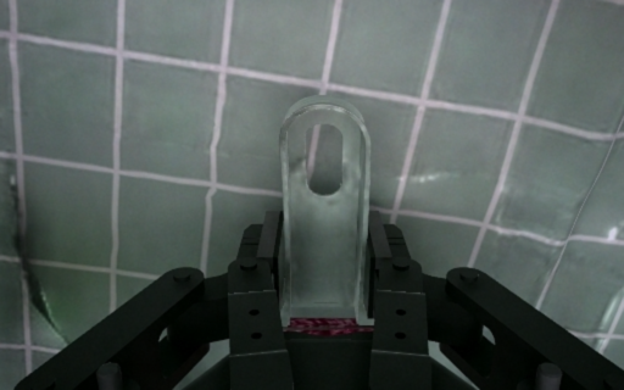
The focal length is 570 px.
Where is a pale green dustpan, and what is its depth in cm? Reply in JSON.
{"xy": [339, 227], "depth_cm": 19.3}
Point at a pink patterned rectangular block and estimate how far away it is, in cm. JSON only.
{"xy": [315, 319], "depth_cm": 23.4}
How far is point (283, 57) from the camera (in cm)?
21.3
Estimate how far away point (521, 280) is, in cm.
24.8
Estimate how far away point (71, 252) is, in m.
0.246
